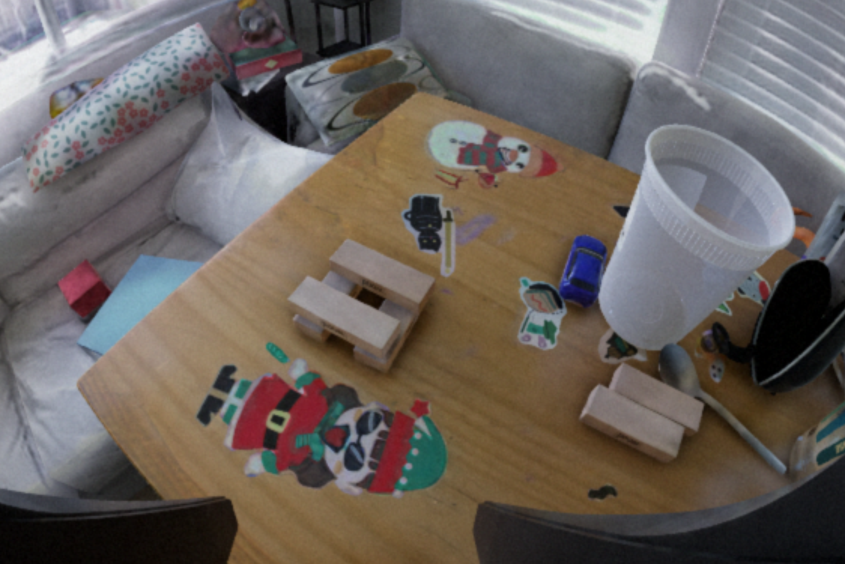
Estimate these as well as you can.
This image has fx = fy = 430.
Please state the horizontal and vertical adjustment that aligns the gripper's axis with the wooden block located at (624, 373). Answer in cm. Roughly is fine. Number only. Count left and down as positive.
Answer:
-18, 7
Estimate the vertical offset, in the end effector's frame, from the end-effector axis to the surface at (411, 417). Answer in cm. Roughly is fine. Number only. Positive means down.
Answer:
9
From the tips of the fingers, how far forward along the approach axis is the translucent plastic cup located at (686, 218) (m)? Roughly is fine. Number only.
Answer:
0.12
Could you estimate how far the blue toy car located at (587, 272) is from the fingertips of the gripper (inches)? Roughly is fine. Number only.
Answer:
11
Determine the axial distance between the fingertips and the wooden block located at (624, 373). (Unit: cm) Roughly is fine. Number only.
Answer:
15
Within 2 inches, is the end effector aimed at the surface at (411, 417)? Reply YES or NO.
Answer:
NO
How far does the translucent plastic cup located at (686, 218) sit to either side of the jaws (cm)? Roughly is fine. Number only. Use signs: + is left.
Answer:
-17
